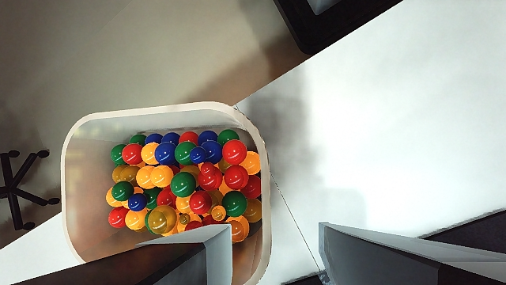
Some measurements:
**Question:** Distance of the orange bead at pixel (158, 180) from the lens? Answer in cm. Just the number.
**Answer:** 12.1

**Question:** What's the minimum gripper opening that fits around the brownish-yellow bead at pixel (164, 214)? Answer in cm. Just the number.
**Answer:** 1.8

